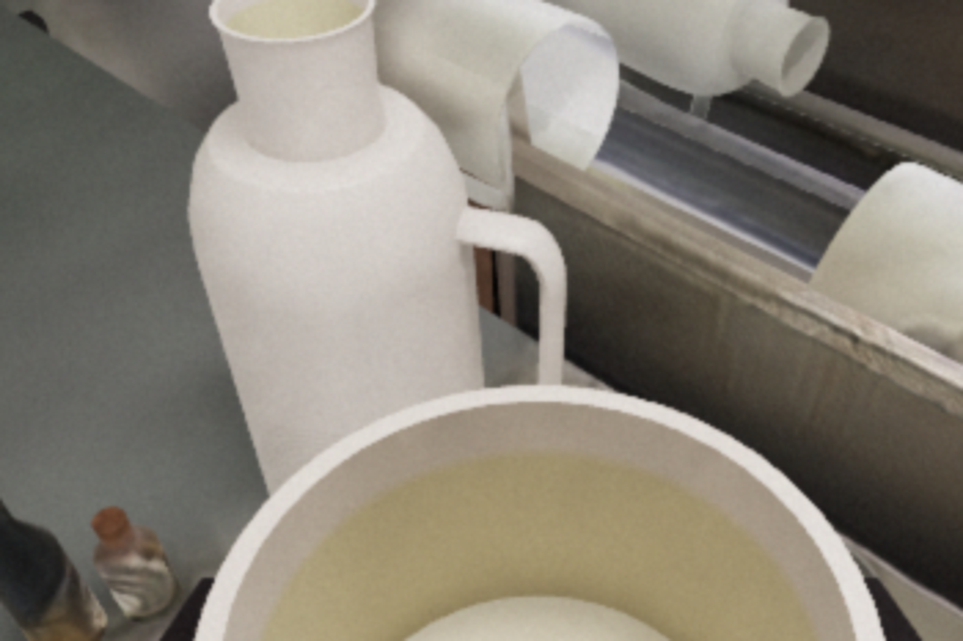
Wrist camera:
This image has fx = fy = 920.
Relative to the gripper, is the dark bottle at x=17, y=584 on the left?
yes

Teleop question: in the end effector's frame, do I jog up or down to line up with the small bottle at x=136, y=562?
down

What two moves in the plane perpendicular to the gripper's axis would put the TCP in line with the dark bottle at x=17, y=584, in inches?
9 inches to the left, 6 inches down

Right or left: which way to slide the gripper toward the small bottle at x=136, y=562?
left

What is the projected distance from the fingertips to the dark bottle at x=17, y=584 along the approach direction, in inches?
11 inches

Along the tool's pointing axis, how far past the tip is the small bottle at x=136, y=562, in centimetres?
31 centimetres

